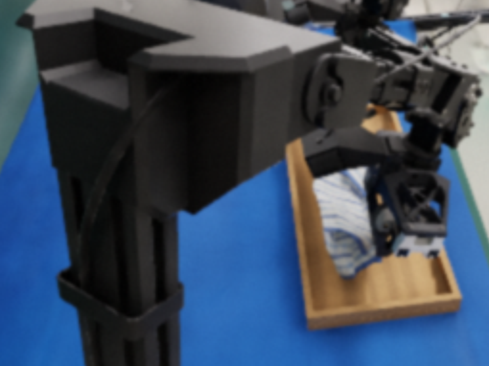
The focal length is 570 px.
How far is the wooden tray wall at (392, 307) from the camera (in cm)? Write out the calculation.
Physical span: about 16.1 cm
Endpoints: (307, 319), (454, 300)
Apparent span = sqrt((454 - 307)^2 + (319 - 300)^2) = 148 px
Distance from the camera = focal length * physical span / apparent span = 570 * 16.1 / 148 = 62.0 cm
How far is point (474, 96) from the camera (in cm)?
47.6
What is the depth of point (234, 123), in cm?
17.6
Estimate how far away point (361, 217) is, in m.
0.681
